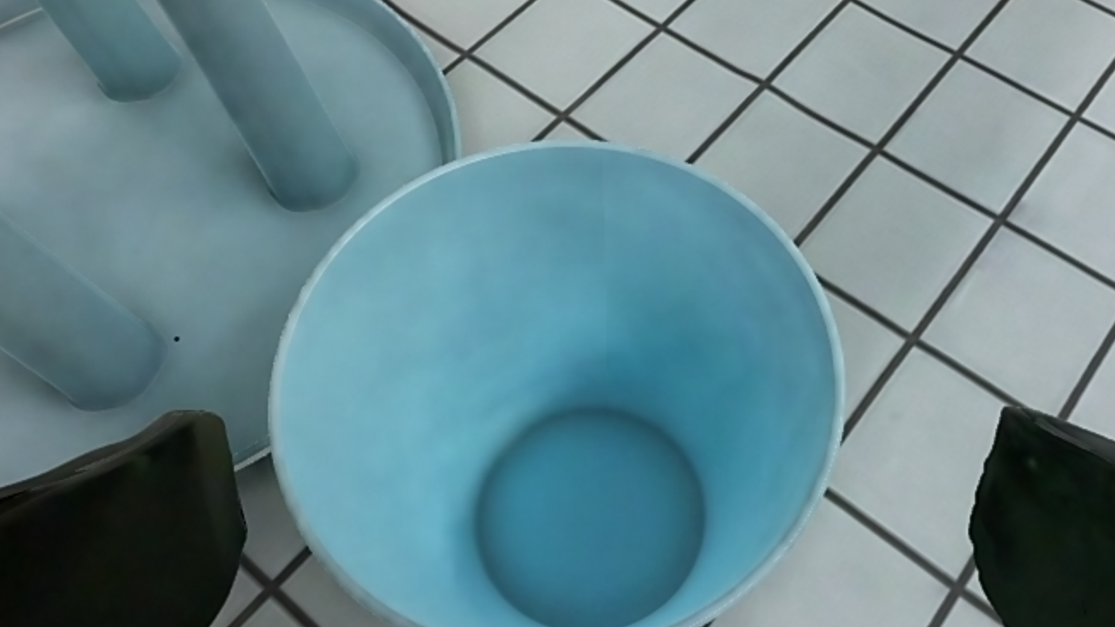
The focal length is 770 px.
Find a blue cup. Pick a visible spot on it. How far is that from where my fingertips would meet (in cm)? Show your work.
Where the fingertips would meet: at (624, 467), depth ≈ 10.5 cm
Blue cup: at (636, 395), depth ≈ 17.5 cm
Forward = object depth - fingertip depth = 17.5 - 10.5 = 7.0 cm
Right of the fingertips ≈ 0.2 cm
Down from the fingertips ≈ -0.7 cm
Distance = sqrt(forward^2 + right^2 + down^2) = sqrt(7.0^2 + 0.2^2 + (-0.7)^2) = 7.0 cm
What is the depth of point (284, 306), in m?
0.196
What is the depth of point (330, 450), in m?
0.111
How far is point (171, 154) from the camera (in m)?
0.217
